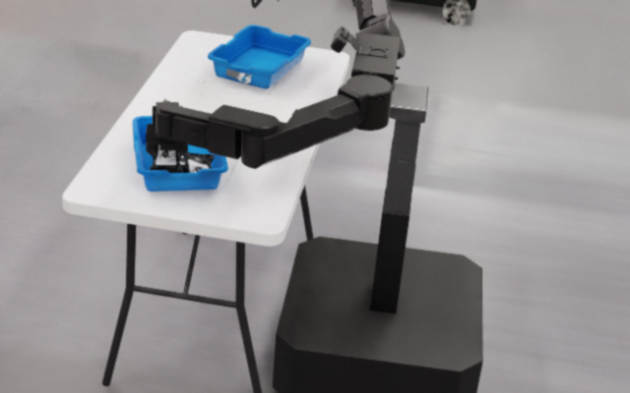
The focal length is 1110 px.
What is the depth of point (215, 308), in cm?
371.9
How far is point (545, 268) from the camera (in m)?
4.075
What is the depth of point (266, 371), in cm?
346.2
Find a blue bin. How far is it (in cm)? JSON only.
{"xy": [238, 60], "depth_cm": 366.0}
